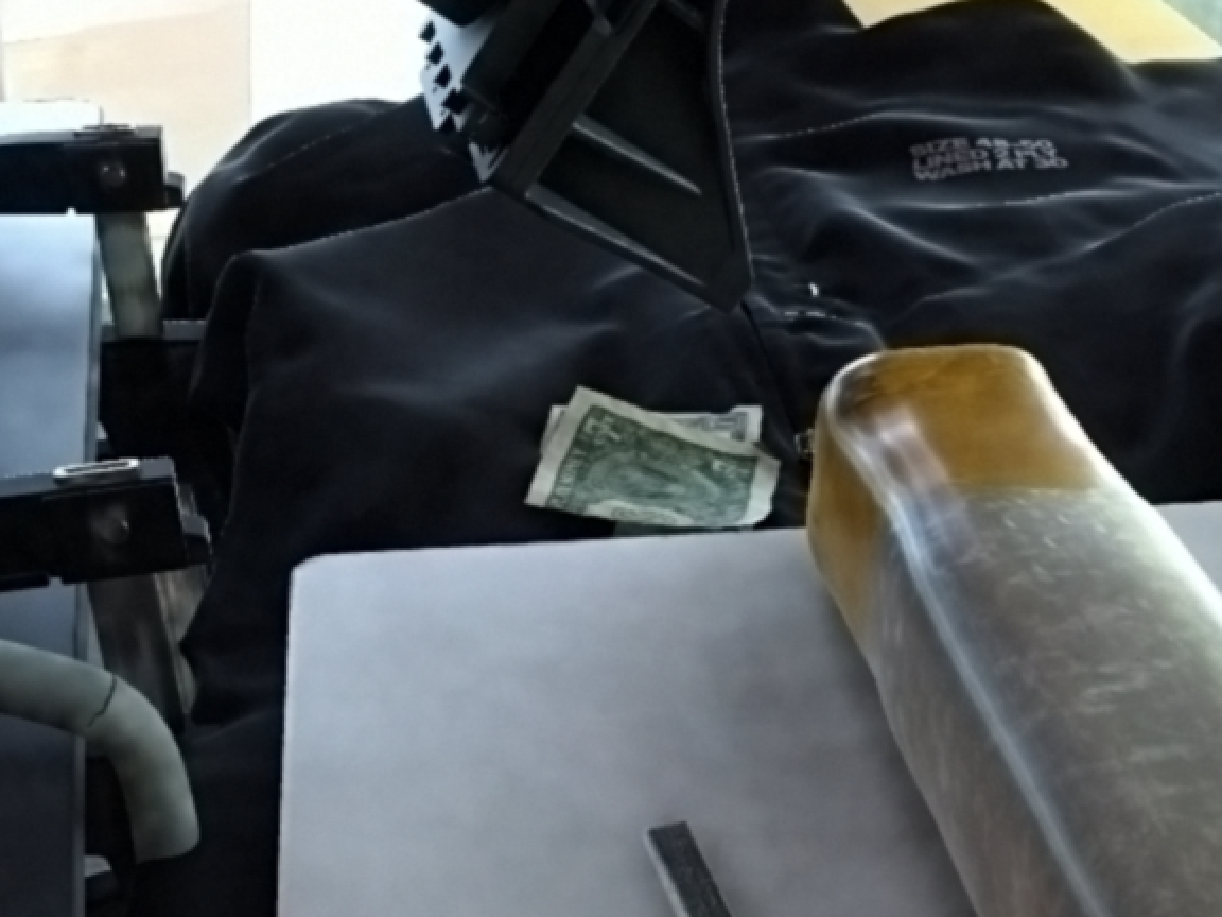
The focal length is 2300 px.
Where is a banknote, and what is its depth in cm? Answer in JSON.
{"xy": [599, 474], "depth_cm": 66.2}
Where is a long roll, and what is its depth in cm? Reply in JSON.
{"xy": [996, 595], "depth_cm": 48.2}
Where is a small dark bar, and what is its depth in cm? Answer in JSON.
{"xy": [679, 860], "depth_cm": 49.6}
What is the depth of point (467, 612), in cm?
58.8
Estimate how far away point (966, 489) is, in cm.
52.0
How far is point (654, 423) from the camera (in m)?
0.686
